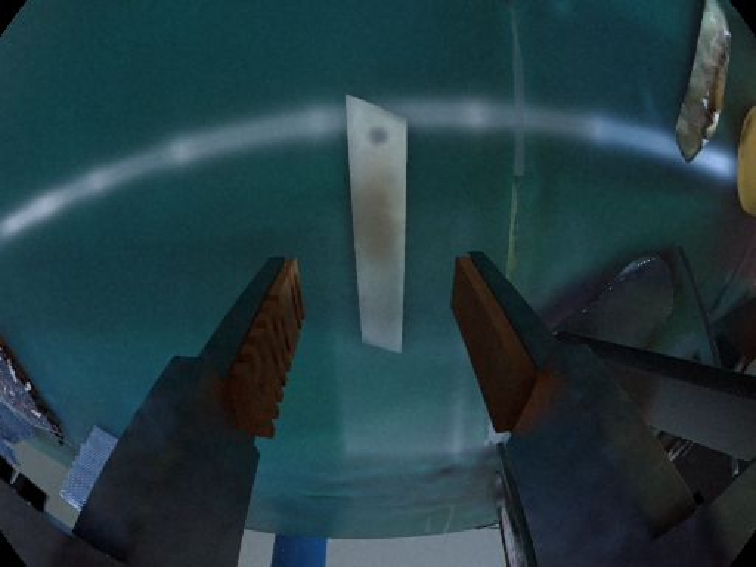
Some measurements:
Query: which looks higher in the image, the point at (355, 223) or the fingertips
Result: In the image, the point at (355, 223) appears higher than the fingertips.
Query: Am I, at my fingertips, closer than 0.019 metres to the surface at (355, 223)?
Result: No
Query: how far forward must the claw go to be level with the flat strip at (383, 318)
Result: 3.5 centimetres ahead.
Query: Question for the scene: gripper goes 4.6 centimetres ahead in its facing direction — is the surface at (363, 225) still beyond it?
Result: No
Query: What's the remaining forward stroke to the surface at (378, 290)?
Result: 3.5 centimetres ahead.
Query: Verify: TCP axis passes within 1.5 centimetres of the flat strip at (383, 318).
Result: No
